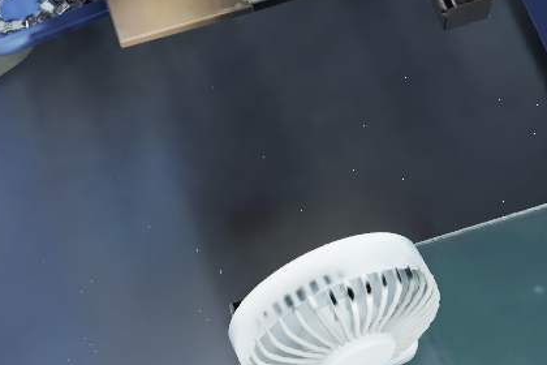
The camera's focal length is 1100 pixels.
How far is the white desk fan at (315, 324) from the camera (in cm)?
68.1
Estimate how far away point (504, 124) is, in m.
1.634
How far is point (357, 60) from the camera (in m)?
1.677
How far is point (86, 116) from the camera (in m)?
1.652
